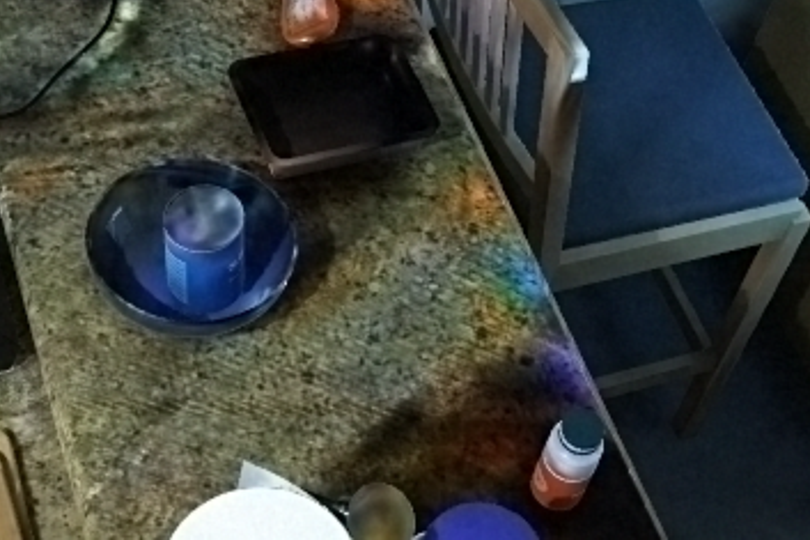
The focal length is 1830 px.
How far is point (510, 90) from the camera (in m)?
2.208
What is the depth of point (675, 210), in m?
2.443
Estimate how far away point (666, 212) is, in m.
2.437
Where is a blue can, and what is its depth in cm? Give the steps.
Pixel: (205, 224)
Edge pixels: (165, 249), (243, 249)
Size in pixels = 243 - 165 = 78 px
Real size ≈ 6.8 cm
Distance from the camera = focal length × real size / size in pixels = 1830 × 6.8 / 78 = 159.5 cm
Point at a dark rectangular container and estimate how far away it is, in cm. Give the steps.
Pixel: (310, 90)
Edge pixels: (248, 121), (419, 84)
Size in pixels = √((419 - 248)² + (121 - 84)²) = 175 px
Real size ≈ 18.6 cm
Distance from the camera = focal length × real size / size in pixels = 1830 × 18.6 / 175 = 194.5 cm
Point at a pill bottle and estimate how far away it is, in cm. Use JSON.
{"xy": [558, 460], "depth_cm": 162.4}
